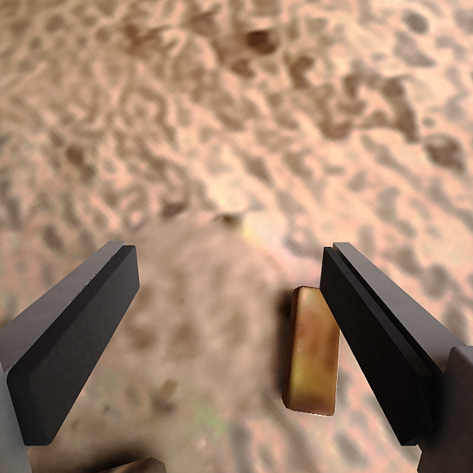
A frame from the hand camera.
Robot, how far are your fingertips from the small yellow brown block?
Roughly 8.3 cm.
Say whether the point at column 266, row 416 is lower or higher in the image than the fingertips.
Lower.
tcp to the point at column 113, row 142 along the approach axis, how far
Roughly 11.3 cm.
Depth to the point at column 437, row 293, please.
Roughly 16.2 cm.
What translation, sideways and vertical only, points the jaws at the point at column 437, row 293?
Right 10.4 cm, down 4.6 cm.
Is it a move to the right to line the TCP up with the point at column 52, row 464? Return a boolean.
False
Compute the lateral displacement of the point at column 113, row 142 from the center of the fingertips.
Left 6.6 cm.
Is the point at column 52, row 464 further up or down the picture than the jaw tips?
Down.
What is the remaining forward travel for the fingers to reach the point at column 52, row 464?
Roughly 2.4 cm.
